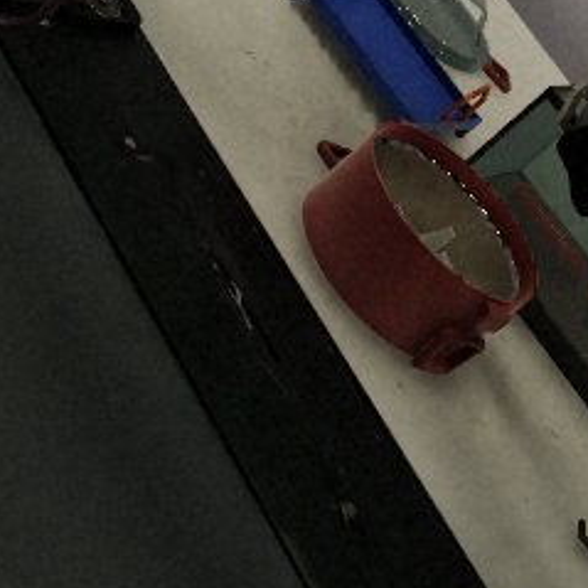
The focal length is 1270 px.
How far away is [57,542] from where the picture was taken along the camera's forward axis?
1.697 ft

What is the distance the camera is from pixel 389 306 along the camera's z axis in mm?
764

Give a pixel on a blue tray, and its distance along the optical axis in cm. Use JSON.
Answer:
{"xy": [353, 11], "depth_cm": 104.2}

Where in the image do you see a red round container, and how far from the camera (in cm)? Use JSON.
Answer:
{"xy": [414, 170], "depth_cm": 86.1}

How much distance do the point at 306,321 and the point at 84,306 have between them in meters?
0.167

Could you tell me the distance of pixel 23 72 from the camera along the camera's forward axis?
69.2 centimetres

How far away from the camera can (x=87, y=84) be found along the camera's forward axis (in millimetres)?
730

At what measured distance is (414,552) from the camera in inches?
26.58

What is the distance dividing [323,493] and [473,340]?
0.569 feet

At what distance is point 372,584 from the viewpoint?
634 mm

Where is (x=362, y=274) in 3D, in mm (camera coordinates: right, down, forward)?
(41, -12, 763)

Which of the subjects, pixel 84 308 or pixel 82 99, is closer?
pixel 84 308

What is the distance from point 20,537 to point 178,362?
0.155 metres

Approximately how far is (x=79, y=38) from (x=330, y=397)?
0.264 metres

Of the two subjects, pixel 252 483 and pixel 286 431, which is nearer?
pixel 252 483

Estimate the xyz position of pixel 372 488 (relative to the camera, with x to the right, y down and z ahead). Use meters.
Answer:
(0.042, 0.103, 0.685)

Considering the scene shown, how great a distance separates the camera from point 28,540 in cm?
50.7

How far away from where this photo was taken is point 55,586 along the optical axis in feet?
1.650

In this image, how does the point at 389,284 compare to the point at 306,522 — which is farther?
the point at 389,284
